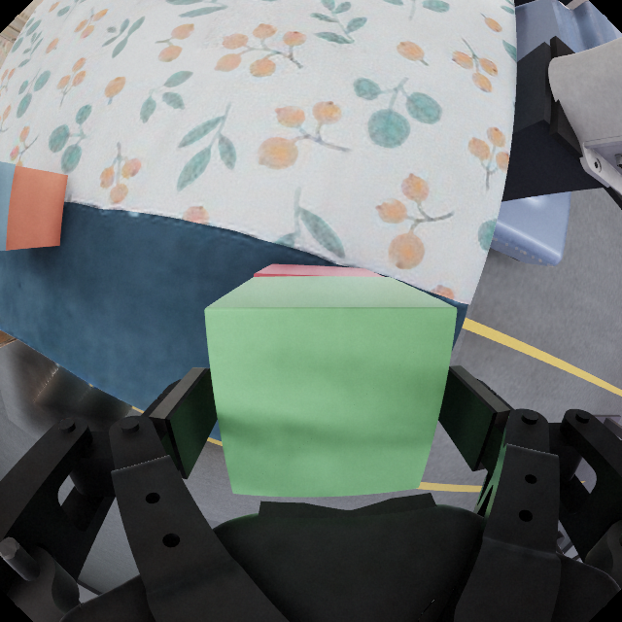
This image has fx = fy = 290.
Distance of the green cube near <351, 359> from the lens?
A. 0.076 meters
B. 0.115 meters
A

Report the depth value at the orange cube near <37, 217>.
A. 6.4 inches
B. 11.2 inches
A

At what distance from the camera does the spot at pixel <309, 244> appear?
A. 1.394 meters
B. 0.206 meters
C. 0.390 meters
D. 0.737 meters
B

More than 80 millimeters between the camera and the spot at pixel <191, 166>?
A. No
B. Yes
B

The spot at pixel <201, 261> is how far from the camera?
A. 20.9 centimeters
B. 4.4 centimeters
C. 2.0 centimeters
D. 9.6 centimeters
A

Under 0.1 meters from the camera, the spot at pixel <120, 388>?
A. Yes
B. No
B

